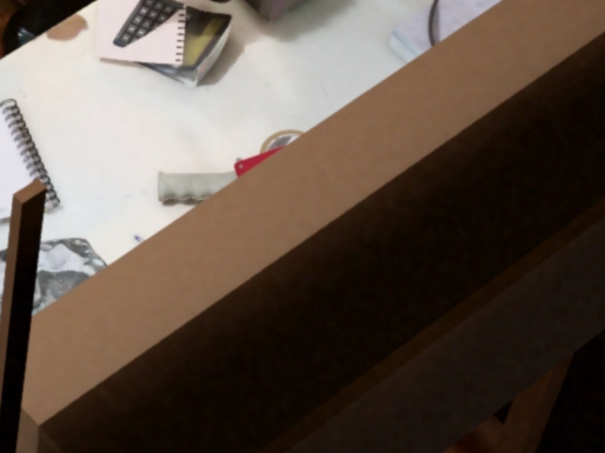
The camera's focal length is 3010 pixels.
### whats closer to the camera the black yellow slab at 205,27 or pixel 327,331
pixel 327,331

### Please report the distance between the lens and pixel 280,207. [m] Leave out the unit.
3.55

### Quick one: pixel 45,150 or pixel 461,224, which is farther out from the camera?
pixel 45,150

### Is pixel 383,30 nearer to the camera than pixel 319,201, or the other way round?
pixel 319,201

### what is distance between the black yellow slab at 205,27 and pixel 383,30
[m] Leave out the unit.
0.29

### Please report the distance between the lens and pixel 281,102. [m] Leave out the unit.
4.55

